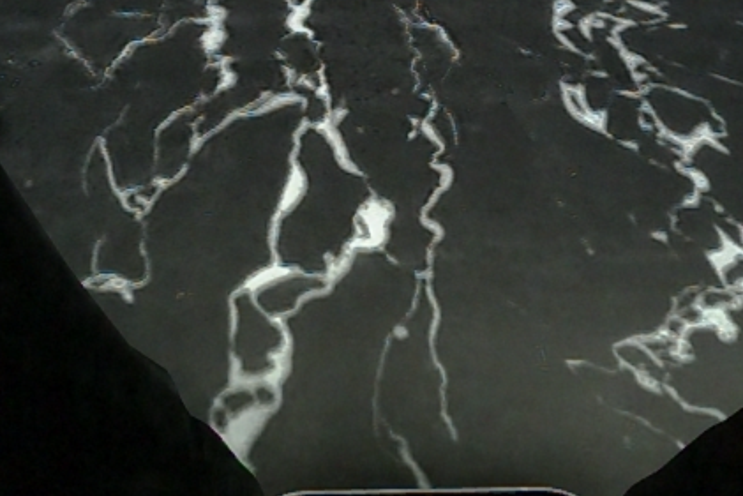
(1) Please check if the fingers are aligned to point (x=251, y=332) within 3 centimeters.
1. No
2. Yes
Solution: 1. No
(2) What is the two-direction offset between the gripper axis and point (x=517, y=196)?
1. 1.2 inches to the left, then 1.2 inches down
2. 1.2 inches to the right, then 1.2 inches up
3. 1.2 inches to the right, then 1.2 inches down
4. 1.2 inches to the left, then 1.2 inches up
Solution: 2. 1.2 inches to the right, then 1.2 inches up
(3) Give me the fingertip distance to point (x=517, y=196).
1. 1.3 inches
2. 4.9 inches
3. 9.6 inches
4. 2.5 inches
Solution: 2. 4.9 inches
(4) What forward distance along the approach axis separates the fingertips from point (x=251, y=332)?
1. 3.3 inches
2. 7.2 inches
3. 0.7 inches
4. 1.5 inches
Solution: 1. 3.3 inches
